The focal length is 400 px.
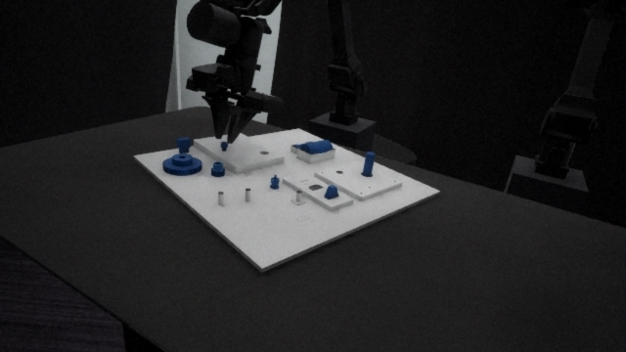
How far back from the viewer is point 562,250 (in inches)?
22.34

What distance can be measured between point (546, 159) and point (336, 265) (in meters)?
0.607

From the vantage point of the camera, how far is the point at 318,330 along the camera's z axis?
1.254 feet

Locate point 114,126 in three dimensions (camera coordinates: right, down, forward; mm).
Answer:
(-420, -105, 840)

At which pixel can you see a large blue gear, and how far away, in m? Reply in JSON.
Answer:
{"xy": [189, 163], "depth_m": 0.654}

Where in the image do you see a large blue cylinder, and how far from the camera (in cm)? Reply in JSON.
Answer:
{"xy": [314, 147], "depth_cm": 74.6}

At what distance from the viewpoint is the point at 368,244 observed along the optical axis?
528 mm

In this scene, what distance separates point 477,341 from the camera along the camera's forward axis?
391 millimetres

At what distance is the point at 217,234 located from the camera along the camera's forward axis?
1.687ft

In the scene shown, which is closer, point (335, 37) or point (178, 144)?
point (178, 144)

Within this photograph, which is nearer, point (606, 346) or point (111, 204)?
point (606, 346)

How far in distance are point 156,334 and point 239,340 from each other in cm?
7.4

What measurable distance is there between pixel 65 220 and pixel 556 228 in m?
0.714

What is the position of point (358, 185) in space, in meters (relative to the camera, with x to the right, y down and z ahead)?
(0.076, 0.015, 0.660)

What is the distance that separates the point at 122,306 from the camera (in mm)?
384

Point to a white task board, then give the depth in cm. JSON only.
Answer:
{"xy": [304, 212], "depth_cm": 57.3}

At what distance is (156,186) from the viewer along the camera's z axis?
61.7 centimetres

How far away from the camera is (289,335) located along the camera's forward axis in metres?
0.373

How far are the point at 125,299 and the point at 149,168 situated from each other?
0.999ft

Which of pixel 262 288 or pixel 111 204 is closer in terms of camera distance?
pixel 262 288
